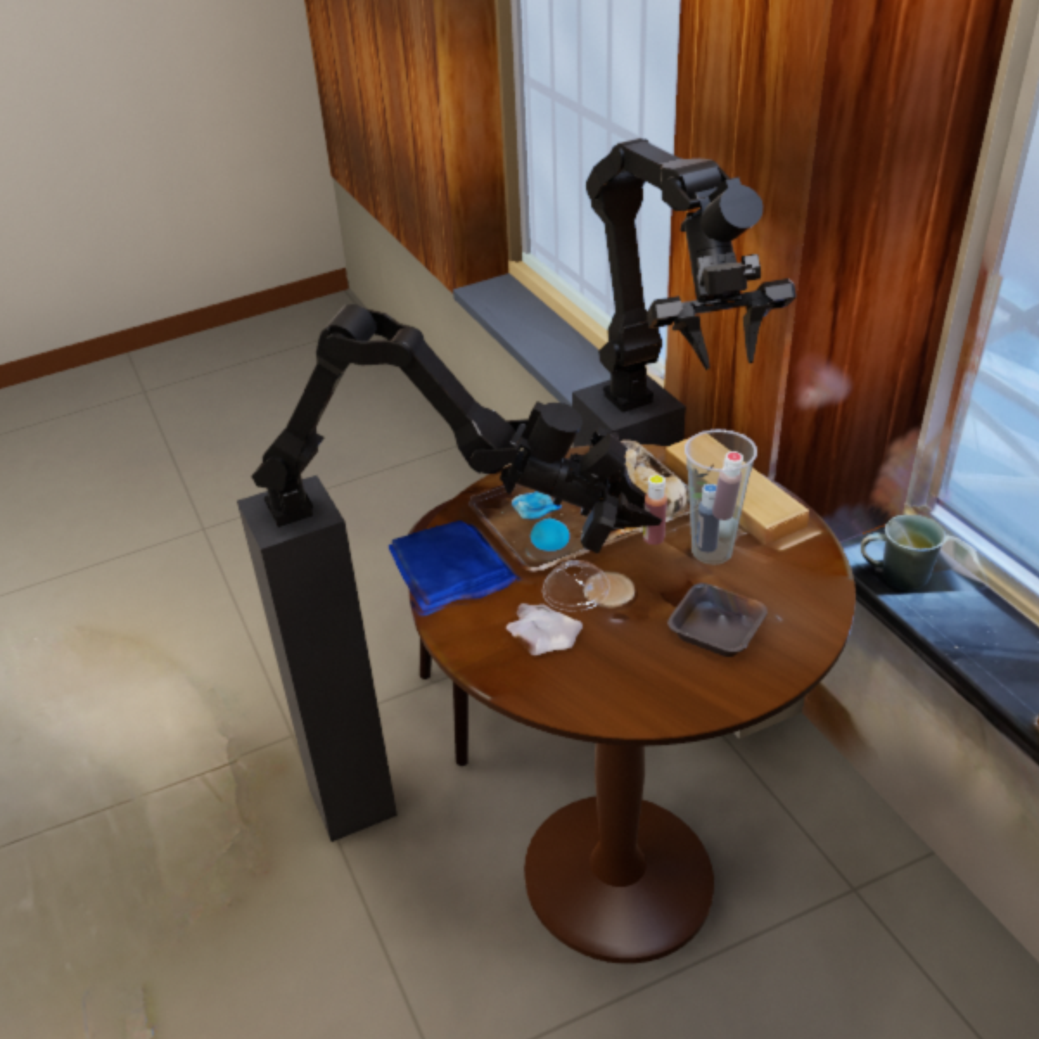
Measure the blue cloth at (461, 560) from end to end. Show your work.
True size ≈ 14.0 cm
Opposite edges: (403, 578), (494, 550)
Size in the image = √((494 − 403)² + (578 − 550)²) = 95 px
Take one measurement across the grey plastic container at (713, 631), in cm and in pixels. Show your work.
True size ≈ 10.5 cm
Opposite edges: (679, 605), (755, 634)
Size in the image = √((755 − 679)² + (634 − 605)²) = 81 px
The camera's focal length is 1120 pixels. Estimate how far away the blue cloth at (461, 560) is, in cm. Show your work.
Depth = focal length × true size / size in the image = 1120 × 14.0 / 95 = 165.1 cm
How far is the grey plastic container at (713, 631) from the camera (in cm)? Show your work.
Depth = focal length × true size / size in the image = 1120 × 10.5 / 81 = 145.2 cm
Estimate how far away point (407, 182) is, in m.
3.089
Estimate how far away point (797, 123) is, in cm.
152.1
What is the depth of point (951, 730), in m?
1.870
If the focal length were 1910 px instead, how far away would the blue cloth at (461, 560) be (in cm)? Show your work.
Depth = focal length × true size / size in the image = 1910 × 14.0 / 95 = 281.5 cm
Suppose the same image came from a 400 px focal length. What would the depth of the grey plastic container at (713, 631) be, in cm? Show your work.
Depth = focal length × true size / size in the image = 400 × 10.5 / 81 = 51.9 cm
